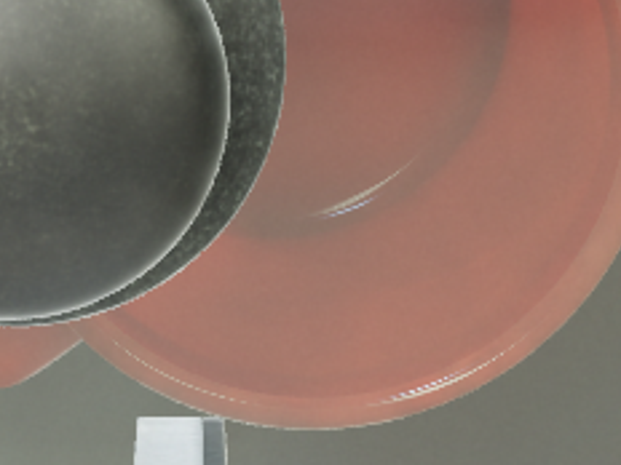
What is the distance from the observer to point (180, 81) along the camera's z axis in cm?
21.3

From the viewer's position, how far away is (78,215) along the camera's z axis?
0.701 ft

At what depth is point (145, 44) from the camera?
211 mm

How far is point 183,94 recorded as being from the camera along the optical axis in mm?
213

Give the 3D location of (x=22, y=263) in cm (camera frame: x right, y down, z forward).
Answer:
(-2.9, 0.3, 21.5)

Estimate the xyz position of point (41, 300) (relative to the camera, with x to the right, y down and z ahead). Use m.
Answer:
(-0.027, 0.007, 0.219)

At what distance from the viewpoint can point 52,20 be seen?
0.682ft

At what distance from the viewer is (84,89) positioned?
21.0 cm

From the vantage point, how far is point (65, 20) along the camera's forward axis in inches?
8.20

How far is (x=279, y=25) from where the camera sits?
0.24m

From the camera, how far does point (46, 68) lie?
208 mm

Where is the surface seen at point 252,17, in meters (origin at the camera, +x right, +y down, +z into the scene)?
(-0.006, -0.023, 0.235)
